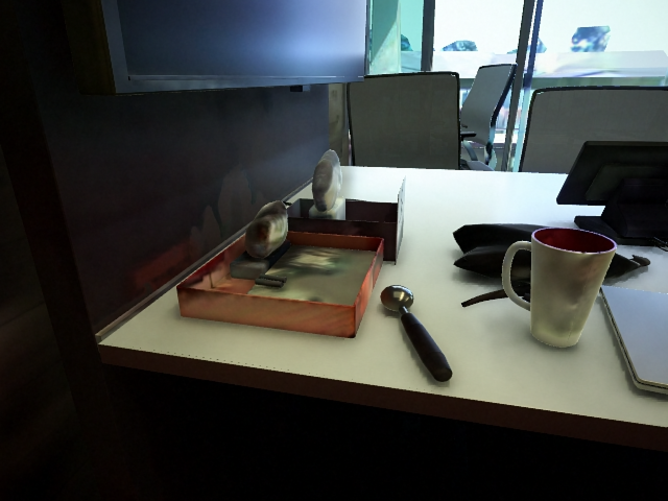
How far from the camera would you say the white mug at (566, 303) is in cm? Use a full sentence. The distance between the lens and the white mug at (566, 303) is 48.4 cm.
What's the as-the-crow-flies distance from the spot at pixel (28, 436) to the chair at (490, 156) in cm? Use a full sentence. Measured in 3D, the distance from the spot at pixel (28, 436) to the chair at (490, 156) is 231.8 cm.
Distance to the caddy at (373, 219) exceeds distance to the red tray at (216, 286) by how much in cm? Use a full sentence. With the red tray at (216, 286) set to zero depth, the caddy at (373, 219) sits at 20.8 cm.
What's the range from the camera to the spot at pixel (452, 195) in cm? Use a full sentence. The spot at pixel (452, 195) appears at a camera distance of 118.9 cm.
Please report the distance between the lens and the spot at pixel (523, 161). In cm, please. Use a full sentence. As far as I can tell, the spot at pixel (523, 161) is 163.1 cm from the camera.
Find the difference in distance from the camera, the chair at (490, 156) versus the ice cream scoop at (425, 342). In cm, please. Use a full sentence. The difference in camera distance, the chair at (490, 156) minus the ice cream scoop at (425, 342), is 192.2 cm.
Pick the farther one: the spot at pixel (209, 244) or the spot at pixel (582, 291). Use a full sentence. Checking the spot at pixel (209, 244) against the spot at pixel (582, 291), the farther from the camera turns out to be the spot at pixel (209, 244).
Please estimate how far the caddy at (373, 219) lies from the white mug at (566, 303). In cm, please. Use a full sentence. The white mug at (566, 303) lies at a distance from the caddy at (373, 219) of about 45.0 cm.
